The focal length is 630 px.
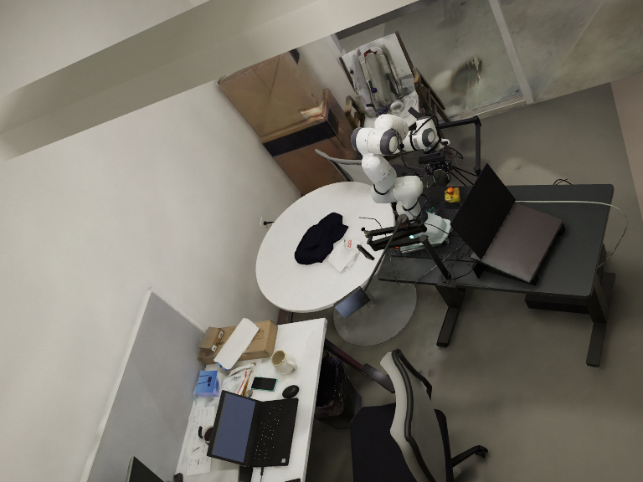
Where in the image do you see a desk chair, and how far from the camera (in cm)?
(403, 433), 235.7 cm

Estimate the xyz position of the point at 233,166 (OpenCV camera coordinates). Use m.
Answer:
(-0.601, -0.510, 4.261)

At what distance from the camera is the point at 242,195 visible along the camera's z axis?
4.290 meters

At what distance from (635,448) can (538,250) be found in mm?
1062

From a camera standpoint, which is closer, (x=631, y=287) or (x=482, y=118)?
(x=631, y=287)

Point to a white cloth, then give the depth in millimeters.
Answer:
(347, 252), 3449 millimeters

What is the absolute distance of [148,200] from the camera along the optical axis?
3446mm

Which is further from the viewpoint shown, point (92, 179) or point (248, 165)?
point (248, 165)

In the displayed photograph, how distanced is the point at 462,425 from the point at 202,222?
191.6 cm

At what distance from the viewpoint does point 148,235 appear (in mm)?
3390

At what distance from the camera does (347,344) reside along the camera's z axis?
13.382ft

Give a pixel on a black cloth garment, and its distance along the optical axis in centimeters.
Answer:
(330, 227), 362.5 centimeters

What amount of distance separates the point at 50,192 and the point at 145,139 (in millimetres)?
777

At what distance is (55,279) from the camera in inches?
110.31

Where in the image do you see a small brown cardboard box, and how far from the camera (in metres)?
(213, 340), 3.425 metres

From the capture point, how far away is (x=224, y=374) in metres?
3.420

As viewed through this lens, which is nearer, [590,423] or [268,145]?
[590,423]

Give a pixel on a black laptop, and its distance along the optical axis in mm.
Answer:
[239, 440], 3019 mm

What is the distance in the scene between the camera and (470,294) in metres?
3.843

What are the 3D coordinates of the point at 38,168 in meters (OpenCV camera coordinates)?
(-1.282, -0.329, 2.842)

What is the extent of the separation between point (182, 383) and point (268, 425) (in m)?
0.566

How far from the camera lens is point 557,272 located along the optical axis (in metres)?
2.739
